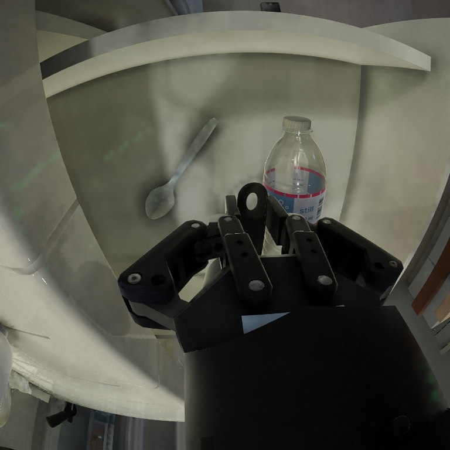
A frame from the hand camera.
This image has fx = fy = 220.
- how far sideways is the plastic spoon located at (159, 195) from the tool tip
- 0.086 metres to the left.
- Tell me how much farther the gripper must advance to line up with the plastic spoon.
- 0.065 metres.
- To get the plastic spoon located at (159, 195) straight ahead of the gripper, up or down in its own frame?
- Down.
